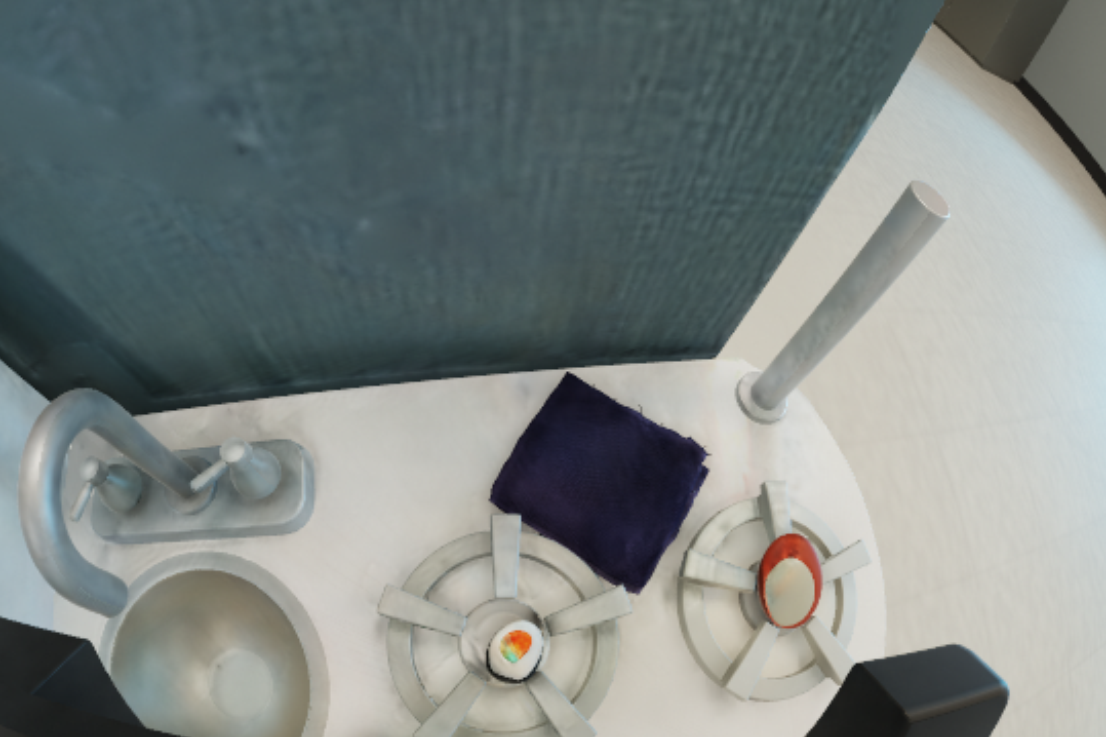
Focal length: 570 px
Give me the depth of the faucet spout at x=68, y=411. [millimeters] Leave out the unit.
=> 190
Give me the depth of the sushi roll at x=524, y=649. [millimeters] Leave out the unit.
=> 265
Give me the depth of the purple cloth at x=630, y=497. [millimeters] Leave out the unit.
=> 337
